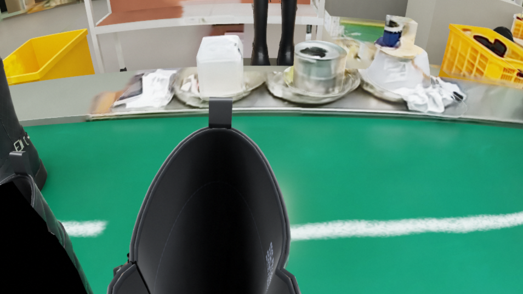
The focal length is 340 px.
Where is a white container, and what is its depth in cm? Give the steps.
Pixel: (224, 54)
Endpoints: (197, 68), (243, 67)
Size in the image = sqrt((243 - 197)**2 + (68 - 67)**2) = 46 px
Real size ~ 10.8 cm
Depth = focal length * real size / size in the image = 340 * 10.8 / 46 = 79.8 cm
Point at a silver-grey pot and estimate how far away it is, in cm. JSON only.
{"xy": [311, 81], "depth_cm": 81.9}
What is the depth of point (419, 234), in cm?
54.4
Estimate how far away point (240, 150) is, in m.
0.167
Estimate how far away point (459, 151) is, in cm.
71.4
